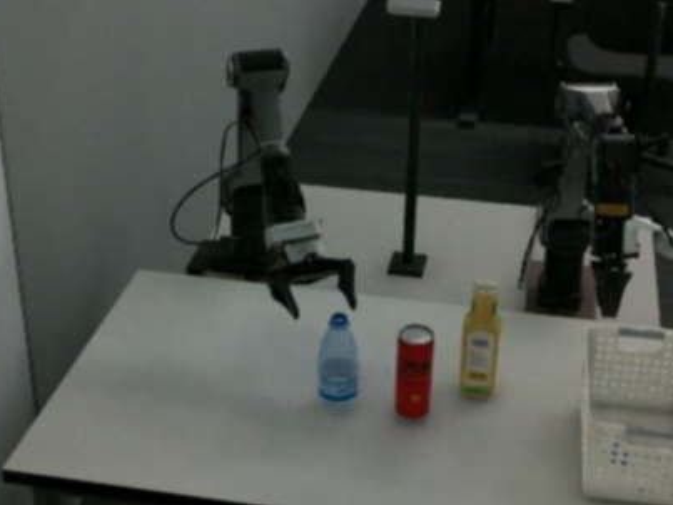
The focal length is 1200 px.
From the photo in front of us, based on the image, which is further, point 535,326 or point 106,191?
point 106,191

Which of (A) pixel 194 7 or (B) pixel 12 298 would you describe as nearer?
(B) pixel 12 298

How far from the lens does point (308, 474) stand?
5.760ft

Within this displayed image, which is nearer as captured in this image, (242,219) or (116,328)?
(116,328)

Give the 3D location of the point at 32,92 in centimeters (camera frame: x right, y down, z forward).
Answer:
(-58.2, -30.6, 230.1)

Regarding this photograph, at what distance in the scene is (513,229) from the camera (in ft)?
8.28

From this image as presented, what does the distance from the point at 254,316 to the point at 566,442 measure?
0.61 m

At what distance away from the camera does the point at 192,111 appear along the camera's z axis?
3358mm

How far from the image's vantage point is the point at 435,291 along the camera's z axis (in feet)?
7.53

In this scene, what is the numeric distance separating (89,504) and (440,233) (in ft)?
3.44

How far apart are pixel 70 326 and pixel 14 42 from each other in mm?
691

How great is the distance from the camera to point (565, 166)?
6.487 ft

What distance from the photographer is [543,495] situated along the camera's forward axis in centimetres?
171.9

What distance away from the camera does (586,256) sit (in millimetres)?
2425

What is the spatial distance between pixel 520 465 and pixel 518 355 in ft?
0.97

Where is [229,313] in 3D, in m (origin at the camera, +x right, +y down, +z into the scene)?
(-0.191, 0.109, 2.141)

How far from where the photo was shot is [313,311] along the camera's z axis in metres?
2.15
